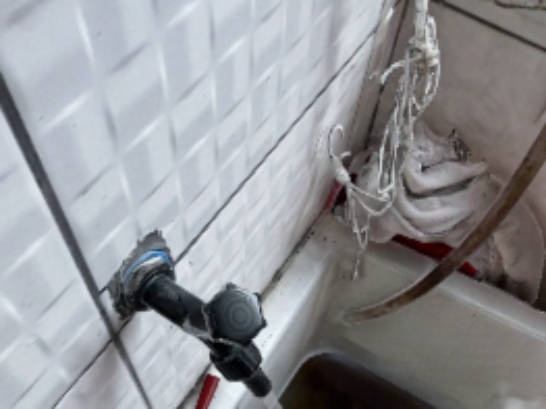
Looking at this photo, what's the depth of the black wall tap at pixel (144, 279), in millimetres? Leave out the unit.
294
The spot at pixel (200, 281) or the black tap fixture at pixel (235, 324): which one is farther away from the camera?
spot at pixel (200, 281)
What is the depth value of the white cord at pixel (420, 69), in millimetres? Leave out the unit.
439
